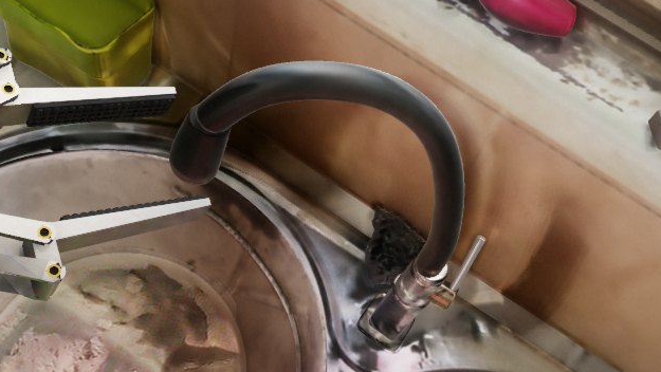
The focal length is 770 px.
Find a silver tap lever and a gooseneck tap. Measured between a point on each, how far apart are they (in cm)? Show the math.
Silver tap lever: at (455, 284), depth ~ 59.9 cm
Gooseneck tap: at (392, 305), depth ~ 63.6 cm
Gap across the image ~ 5.2 cm
Depth gap = 63.6 - 59.9 = 3.7 cm
Distance = sqrt(gap across the image**2 + depth gap**2) = sqrt(5.2**2 + 3.7**2) = 6.4 cm
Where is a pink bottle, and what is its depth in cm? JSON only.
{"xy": [549, 13], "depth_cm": 52.3}
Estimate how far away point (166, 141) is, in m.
0.740
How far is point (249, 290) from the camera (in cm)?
73.5
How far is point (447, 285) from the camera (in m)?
0.602
